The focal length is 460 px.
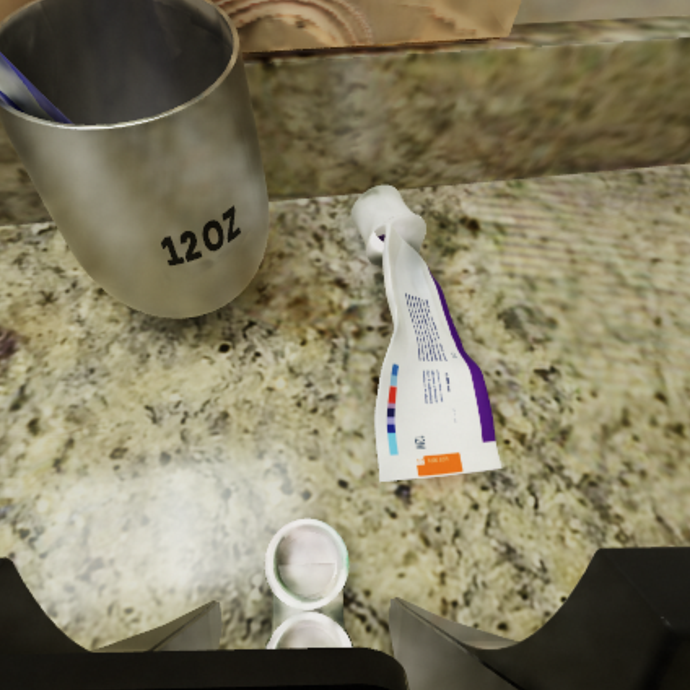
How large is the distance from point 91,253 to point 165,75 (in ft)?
0.270

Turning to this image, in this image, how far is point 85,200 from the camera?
14.4 centimetres

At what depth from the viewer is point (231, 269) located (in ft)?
0.618

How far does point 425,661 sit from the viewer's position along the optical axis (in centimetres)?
10.7

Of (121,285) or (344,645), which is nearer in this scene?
(344,645)

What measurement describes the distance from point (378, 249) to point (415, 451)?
101 mm

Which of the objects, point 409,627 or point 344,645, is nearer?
point 409,627

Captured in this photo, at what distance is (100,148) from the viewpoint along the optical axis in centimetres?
12.9

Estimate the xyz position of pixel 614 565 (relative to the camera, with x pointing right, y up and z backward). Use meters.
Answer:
(0.028, -0.023, -0.049)

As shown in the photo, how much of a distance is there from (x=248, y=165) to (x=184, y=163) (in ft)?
0.099

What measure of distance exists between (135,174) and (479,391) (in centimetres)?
15.8

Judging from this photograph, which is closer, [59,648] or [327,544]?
[59,648]

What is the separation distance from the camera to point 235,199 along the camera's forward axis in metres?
0.167

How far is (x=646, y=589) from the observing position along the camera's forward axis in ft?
0.149

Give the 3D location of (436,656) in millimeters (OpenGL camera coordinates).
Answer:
(20, -69, -99)

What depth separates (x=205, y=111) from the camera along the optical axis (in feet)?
0.450

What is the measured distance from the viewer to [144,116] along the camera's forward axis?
0.667 ft
